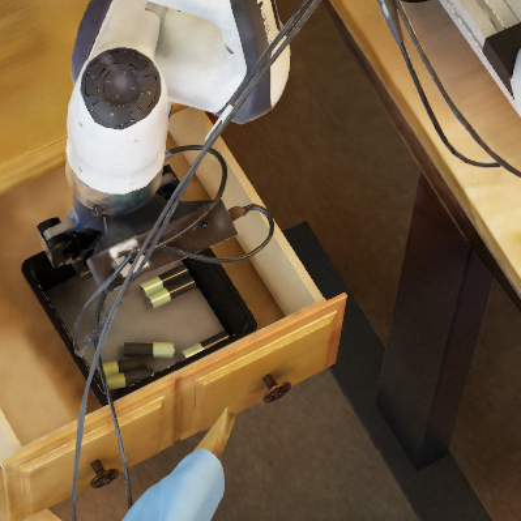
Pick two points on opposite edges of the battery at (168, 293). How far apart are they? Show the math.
Physical span ≈ 5.0 cm
Edge pixels: (149, 303), (194, 280)
Span in pixels = sqrt((194 - 149)^2 + (303 - 280)^2) = 51 px
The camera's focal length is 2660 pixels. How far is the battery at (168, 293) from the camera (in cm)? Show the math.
Depth = focal length * physical span / span in pixels = 2660 * 5.0 / 51 = 260.8 cm
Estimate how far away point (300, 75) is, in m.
3.400
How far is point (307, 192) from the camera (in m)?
3.325
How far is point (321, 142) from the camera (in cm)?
335.6
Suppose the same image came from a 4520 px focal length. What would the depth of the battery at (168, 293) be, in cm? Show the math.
Depth = focal length * physical span / span in pixels = 4520 * 5.0 / 51 = 443.1 cm
